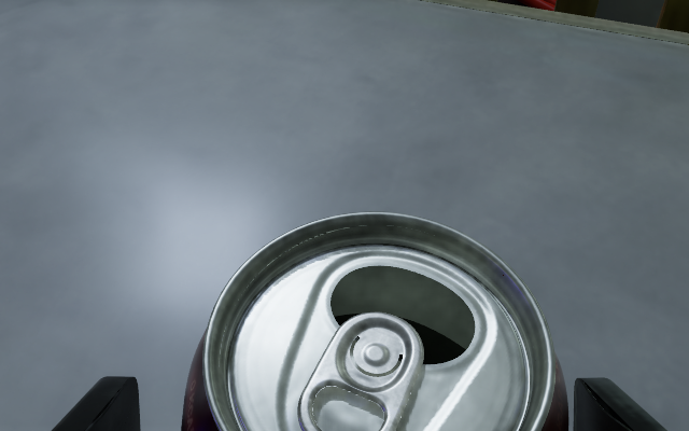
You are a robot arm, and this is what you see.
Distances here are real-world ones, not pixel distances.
line length the spot at pixel x=104, y=357 to the spot at pixel x=674, y=21: 37.7 cm.
depth to the spot at pixel x=104, y=357: 25.8 cm.
3D dist the spot at pixel x=626, y=256 to the spot at pixel x=545, y=162: 5.2 cm.
the spot at pixel x=626, y=256 camera distance: 28.3 cm.
farther item, the spot at pixel x=676, y=313 vs the spot at pixel x=545, y=162: The spot at pixel x=545, y=162.
